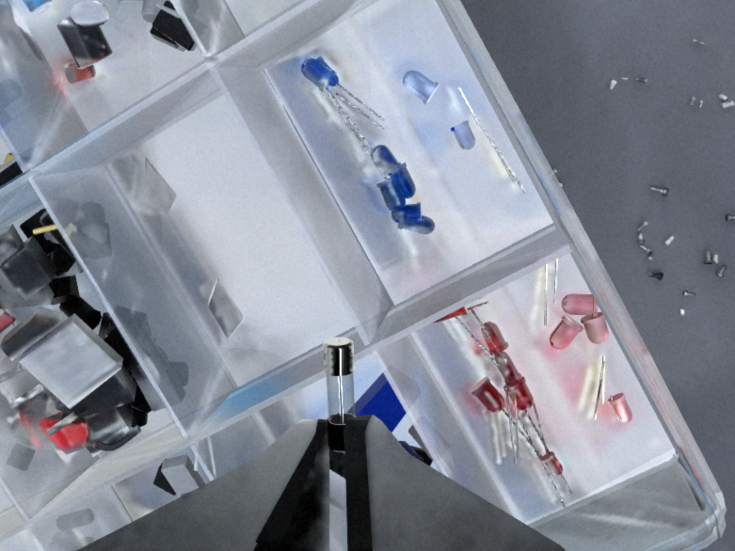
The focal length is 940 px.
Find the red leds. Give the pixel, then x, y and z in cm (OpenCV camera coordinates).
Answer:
[482,392], at (2.7, 2.8, 22.4)

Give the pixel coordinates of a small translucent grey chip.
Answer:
(227,306)

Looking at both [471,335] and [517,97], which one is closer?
[471,335]

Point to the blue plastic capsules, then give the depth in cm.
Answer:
(415,221), 22.0 cm

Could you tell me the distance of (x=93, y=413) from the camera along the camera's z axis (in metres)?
0.212

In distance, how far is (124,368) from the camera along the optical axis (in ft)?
0.719

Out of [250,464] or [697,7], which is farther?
[697,7]

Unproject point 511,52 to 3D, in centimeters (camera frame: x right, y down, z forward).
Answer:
(4.4, -6.8, 28.8)

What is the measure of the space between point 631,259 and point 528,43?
0.243 feet

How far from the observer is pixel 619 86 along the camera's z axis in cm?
28.6

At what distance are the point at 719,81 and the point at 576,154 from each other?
47 mm

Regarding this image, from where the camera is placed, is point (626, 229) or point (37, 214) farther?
point (626, 229)

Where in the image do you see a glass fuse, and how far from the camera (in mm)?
[343, 393], 159 mm

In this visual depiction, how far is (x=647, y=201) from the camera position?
0.958 ft

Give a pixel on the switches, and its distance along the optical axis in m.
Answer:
[106, 367], 0.206 m

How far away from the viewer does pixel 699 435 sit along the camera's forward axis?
29.9cm

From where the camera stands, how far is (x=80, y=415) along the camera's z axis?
21.2cm

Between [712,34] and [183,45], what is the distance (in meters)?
0.160

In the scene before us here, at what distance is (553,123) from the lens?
291 mm

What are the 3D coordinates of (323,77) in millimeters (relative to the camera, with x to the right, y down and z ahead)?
(-10, -45, 217)

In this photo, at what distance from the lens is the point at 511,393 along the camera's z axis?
0.223 m
